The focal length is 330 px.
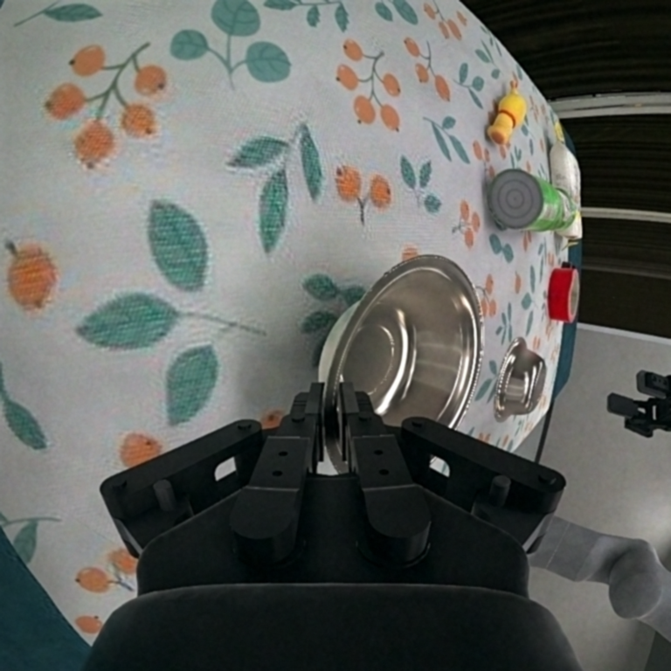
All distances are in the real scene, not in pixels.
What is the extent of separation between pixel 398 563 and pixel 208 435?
7.3 cm

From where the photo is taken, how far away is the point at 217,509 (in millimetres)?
66

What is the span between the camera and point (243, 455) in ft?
0.34

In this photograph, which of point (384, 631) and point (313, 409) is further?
point (313, 409)

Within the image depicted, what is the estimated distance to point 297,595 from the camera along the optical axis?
2.3 centimetres

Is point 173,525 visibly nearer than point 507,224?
Yes

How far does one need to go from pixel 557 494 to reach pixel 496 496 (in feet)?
0.06

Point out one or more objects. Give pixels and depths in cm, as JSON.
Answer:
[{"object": "yellow rubber chicken", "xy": [499, 136], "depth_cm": 28.6}, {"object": "green chips can", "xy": [554, 211], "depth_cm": 29.5}, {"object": "red tape roll", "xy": [559, 300], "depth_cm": 48.5}]

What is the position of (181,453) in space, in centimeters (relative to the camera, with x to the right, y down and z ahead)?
(-4.7, 3.6, 8.7)

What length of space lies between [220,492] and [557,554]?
2.159 ft

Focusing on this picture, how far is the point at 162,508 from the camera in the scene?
0.07 metres

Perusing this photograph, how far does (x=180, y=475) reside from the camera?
7.8cm

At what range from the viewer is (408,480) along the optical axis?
0.07 metres

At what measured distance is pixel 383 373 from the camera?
21.2cm

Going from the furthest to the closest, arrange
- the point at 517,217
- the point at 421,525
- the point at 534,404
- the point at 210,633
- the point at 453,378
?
1. the point at 534,404
2. the point at 517,217
3. the point at 453,378
4. the point at 421,525
5. the point at 210,633

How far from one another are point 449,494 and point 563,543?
613 millimetres

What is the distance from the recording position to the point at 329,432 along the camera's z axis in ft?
0.44

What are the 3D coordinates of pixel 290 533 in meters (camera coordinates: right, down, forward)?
(-0.008, 0.037, 0.054)
